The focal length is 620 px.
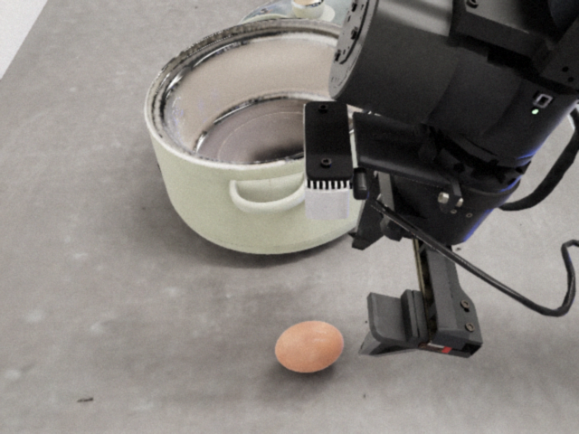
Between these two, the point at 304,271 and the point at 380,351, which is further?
the point at 304,271

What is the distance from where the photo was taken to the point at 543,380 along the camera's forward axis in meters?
0.498

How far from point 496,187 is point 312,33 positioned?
1.330ft

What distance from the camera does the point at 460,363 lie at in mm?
518

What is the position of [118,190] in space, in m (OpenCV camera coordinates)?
(-0.200, -0.031, 0.723)

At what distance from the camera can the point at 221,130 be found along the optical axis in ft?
2.291

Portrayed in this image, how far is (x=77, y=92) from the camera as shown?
2.873 ft

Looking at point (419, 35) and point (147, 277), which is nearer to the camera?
point (419, 35)

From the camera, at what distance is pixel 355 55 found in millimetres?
259

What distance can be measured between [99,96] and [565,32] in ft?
2.381

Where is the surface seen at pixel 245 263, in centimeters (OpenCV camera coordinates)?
(-4.4, 4.7, 62.2)

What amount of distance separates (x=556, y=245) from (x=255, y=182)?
29.4 cm

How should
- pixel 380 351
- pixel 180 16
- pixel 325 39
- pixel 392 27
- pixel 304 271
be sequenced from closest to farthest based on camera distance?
pixel 392 27, pixel 380 351, pixel 304 271, pixel 325 39, pixel 180 16

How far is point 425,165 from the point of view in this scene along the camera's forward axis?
30.5 centimetres

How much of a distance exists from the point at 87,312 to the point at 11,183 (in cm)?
24.8

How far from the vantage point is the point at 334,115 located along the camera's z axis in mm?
318

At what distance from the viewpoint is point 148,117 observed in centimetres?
58.2
